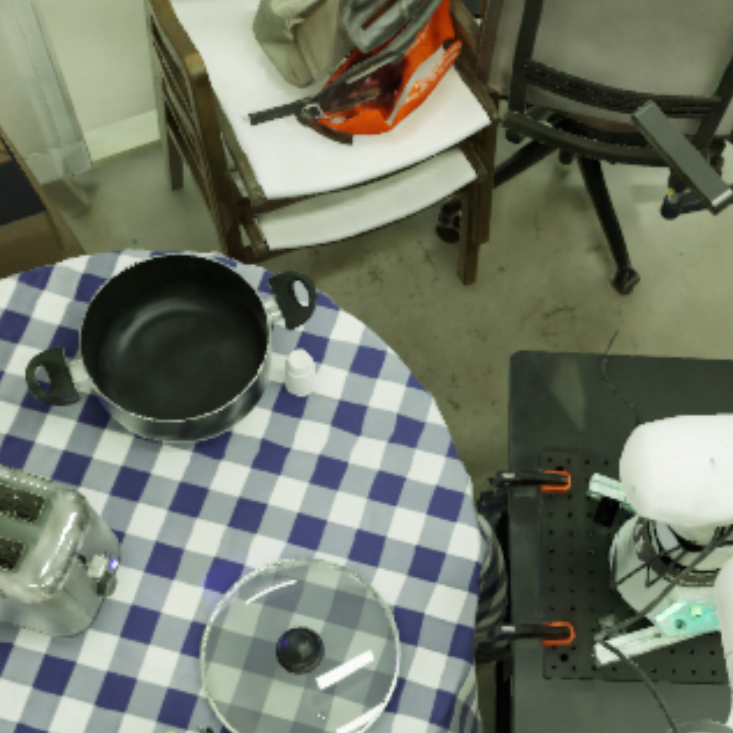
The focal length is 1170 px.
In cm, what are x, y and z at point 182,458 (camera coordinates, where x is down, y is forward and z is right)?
(12.3, 156.6, -24.4)

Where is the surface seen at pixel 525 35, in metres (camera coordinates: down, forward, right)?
(-0.519, 1.863, 0.252)

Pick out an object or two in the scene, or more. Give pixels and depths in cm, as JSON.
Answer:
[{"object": "black pot", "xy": [179, 316], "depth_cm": 165.5}, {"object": "rucksack", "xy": [309, 28], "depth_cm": 197.3}, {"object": "clear glass pot lid", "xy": [318, 662], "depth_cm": 141.4}]

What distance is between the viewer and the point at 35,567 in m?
1.307

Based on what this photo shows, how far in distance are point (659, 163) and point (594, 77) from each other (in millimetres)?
180

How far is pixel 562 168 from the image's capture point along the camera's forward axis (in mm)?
2685

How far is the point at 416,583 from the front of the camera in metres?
1.494

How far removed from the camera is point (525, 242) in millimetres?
2597

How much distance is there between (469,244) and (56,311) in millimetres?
1014

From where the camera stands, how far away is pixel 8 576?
1302 millimetres

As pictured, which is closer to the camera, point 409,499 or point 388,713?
point 388,713

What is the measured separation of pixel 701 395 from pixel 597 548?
0.283m

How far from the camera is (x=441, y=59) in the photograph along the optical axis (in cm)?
202.0

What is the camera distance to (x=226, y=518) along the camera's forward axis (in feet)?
5.018

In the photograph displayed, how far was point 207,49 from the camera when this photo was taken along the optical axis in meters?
2.082

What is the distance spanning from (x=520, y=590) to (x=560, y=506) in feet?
0.409
